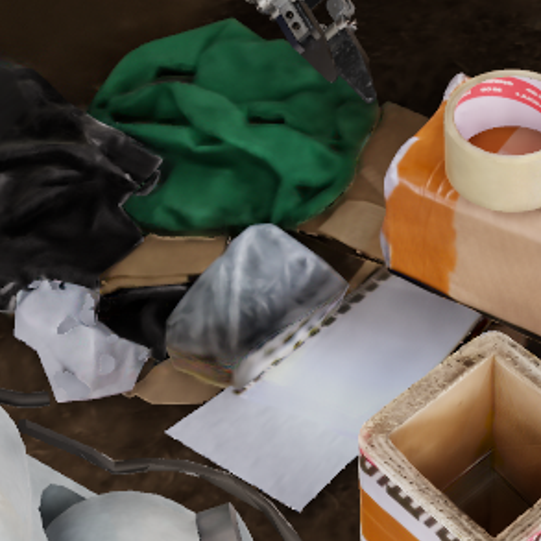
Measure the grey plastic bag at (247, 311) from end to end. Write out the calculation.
Real size ≈ 15.6 cm
Edges: (187, 372), (309, 250)
Size in the image = √((309 − 187)² + (372 − 250)²) = 173 px
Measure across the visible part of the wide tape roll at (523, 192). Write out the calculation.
Real size ≈ 9.9 cm
Edges: (512, 70), (512, 212)
Size in the image = 212 − 70 = 142 px
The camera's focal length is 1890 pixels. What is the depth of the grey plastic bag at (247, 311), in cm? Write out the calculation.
Depth = focal length × real size / size in the image = 1890 × 15.6 / 173 = 170.4 cm
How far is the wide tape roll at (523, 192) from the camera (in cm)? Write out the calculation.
Depth = focal length × real size / size in the image = 1890 × 9.9 / 142 = 131.8 cm
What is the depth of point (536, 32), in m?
1.935
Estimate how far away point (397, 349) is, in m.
1.639
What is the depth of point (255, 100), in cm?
185.7
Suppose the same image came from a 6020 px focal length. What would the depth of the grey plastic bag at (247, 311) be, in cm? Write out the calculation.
Depth = focal length × real size / size in the image = 6020 × 15.6 / 173 = 542.8 cm
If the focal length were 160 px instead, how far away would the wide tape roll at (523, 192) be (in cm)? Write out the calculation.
Depth = focal length × real size / size in the image = 160 × 9.9 / 142 = 11.2 cm
